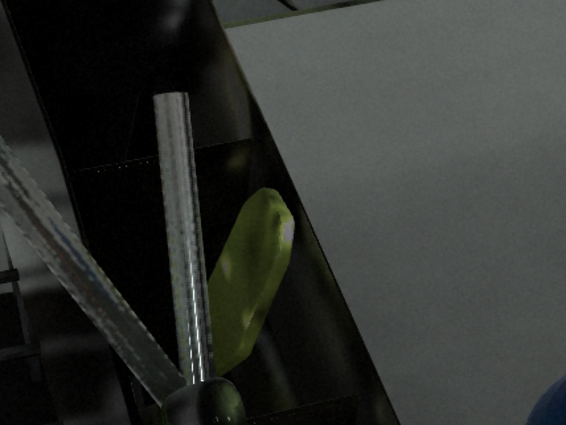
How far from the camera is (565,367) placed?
1.971 ft

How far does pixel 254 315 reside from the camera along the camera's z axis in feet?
1.304

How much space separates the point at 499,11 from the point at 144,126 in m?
0.246

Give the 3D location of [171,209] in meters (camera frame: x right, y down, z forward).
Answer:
(-0.024, -0.001, 0.372)

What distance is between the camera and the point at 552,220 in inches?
25.69

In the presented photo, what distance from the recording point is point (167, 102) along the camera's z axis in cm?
37.2

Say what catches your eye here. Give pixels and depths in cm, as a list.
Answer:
- green utensil [267, 252]: 39.5 cm
- curved silver rod [68, 260]: 31.4 cm
- straight silver rod [185, 249]: 37.1 cm
- black utensil [150, 16]: 49.2 cm

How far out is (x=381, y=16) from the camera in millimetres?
740

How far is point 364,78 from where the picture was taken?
710mm

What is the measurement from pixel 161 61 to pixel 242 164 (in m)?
0.068

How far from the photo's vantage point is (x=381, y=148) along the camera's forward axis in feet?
2.231

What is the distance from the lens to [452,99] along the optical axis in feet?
2.302

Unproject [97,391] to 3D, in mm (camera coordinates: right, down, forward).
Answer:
(-45, 43, 424)

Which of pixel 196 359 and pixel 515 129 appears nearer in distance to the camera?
pixel 196 359

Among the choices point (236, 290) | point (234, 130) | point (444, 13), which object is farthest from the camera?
point (444, 13)

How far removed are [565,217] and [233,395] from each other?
0.389 metres

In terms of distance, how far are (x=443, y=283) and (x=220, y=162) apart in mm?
202

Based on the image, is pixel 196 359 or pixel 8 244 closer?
pixel 196 359
